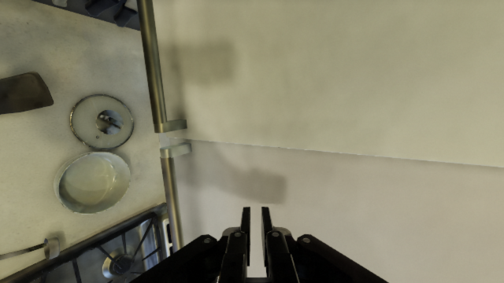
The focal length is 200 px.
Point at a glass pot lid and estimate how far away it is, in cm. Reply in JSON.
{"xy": [114, 127], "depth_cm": 64.1}
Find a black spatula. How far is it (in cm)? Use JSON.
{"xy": [35, 95], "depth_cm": 47.6}
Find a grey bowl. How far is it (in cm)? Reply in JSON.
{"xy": [79, 181], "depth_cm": 59.8}
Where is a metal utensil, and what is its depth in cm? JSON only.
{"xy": [50, 251], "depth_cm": 51.5}
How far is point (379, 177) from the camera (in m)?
0.15
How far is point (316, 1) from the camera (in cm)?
14.5
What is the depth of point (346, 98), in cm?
14.6
